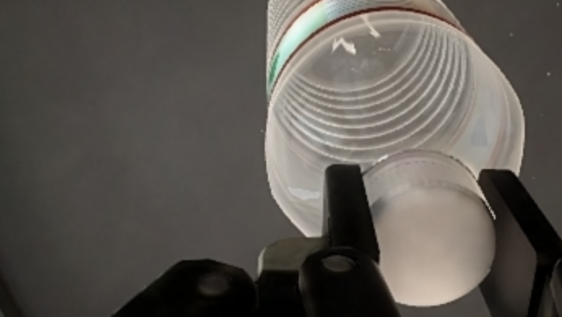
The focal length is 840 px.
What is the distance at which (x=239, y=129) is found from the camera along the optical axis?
417 millimetres

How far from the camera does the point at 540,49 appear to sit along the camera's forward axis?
0.405 meters

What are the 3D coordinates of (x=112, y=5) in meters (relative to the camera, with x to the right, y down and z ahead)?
(-0.079, -0.071, 0.389)

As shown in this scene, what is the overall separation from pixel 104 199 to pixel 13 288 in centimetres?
7.5

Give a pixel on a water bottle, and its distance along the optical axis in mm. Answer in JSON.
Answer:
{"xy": [371, 13], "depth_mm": 201}

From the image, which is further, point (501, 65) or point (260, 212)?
point (260, 212)

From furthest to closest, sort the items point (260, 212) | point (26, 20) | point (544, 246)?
point (260, 212) > point (26, 20) > point (544, 246)

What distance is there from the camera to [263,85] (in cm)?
40.8

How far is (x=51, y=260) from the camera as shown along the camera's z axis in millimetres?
444

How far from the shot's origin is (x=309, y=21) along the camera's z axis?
217mm

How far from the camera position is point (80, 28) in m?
0.393

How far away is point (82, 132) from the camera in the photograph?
16.31 inches

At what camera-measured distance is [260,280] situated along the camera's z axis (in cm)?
13.0

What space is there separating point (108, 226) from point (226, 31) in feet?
0.401

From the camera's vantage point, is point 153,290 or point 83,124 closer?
point 153,290

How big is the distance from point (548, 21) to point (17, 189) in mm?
275

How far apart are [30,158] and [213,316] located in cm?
33.0

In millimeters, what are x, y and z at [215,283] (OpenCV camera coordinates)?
(-9, 17, 117)
